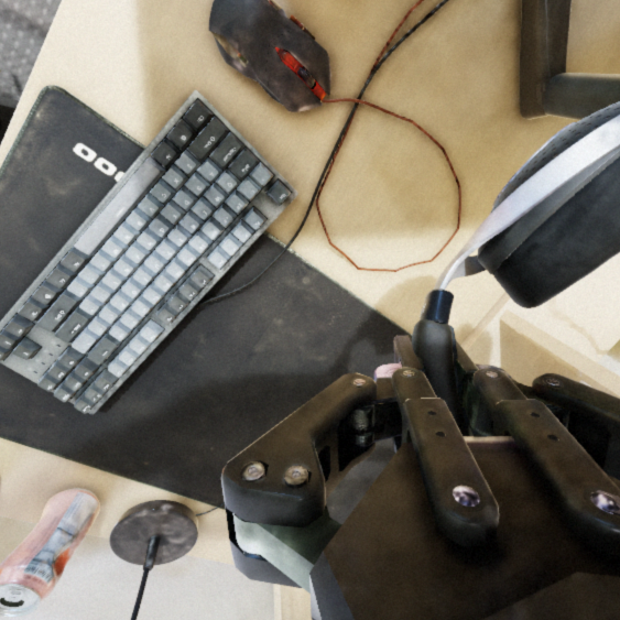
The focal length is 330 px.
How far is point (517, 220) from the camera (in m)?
0.142
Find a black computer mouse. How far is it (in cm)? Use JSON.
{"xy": [284, 60], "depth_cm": 30.3}
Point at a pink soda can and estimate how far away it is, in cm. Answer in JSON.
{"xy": [7, 585], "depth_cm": 35.0}
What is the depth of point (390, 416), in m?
0.115
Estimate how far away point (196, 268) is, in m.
0.367
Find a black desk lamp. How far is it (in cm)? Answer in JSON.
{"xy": [154, 532], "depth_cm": 49.4}
